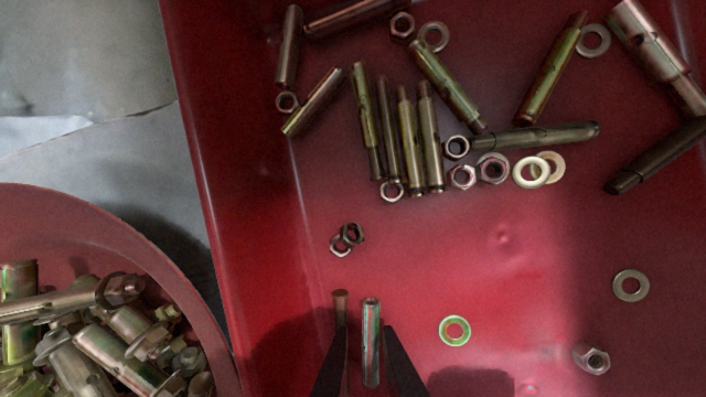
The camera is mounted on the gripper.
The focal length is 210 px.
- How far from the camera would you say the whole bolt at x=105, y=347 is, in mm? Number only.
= 91
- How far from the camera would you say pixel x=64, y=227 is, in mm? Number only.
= 94
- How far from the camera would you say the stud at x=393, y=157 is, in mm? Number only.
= 102
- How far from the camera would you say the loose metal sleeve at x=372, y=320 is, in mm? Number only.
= 103
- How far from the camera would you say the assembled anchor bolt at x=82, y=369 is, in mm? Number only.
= 88
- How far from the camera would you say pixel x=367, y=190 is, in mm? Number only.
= 110
